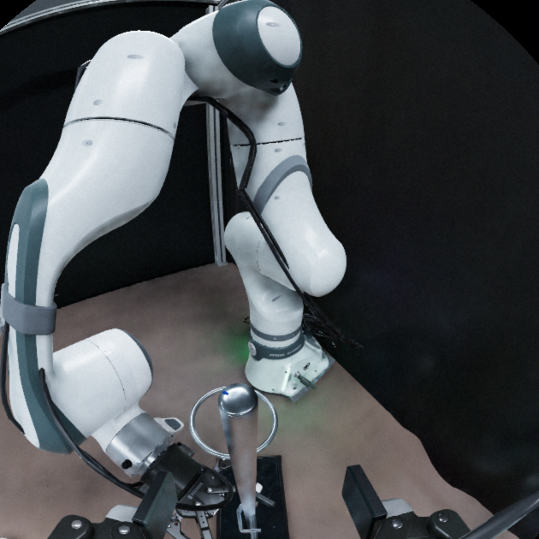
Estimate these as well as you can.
What's the depth of the black rectangular slab at <239, 533> in this frame? Answer in meters. Leave out the unit. 0.315
Say whether the spot at pixel <207, 457> is less than 0.67m from the pincer tips. Yes
Determine the lateral and vertical displacement of the end effector required to align it with the black rectangular slab at <239, 533> in the gripper frame. Answer in meters. Leave out the unit. Positive means right and up. (-0.028, -0.315)
which way to nudge the arm for the spot at pixel <529, 373>, left or right right
depth from camera for the spot at pixel <272, 435>
Answer in meters. Leave out the unit. 0.204
Check whether the end effector's approach axis comes within 0.012m of the spot at pixel <272, 435>. No
